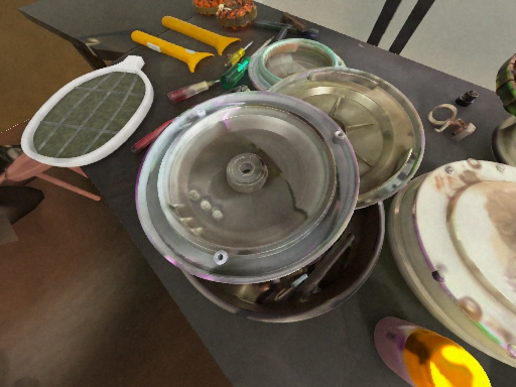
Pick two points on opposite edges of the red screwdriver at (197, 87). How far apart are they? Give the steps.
Physical size: about 11.1 cm
Opposite edges: (169, 98), (219, 80)
Size in pixels = sqrt((219 - 169)^2 + (98 - 80)^2) = 53 px
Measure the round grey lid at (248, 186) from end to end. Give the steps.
Physical size: about 19.4 cm
Opposite edges: (137, 209), (357, 165)
Size in pixels = sqrt((357 - 137)^2 + (209 - 165)^2) = 224 px
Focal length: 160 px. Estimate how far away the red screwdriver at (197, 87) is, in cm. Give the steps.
Depth = focal length * physical size / size in pixels = 160 * 11.1 / 53 = 33.5 cm
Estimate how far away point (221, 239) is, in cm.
13.4
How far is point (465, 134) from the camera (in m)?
0.271
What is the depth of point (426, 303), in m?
0.161
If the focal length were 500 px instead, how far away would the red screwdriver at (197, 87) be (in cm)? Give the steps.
Depth = focal length * physical size / size in pixels = 500 * 11.1 / 53 = 104.7 cm
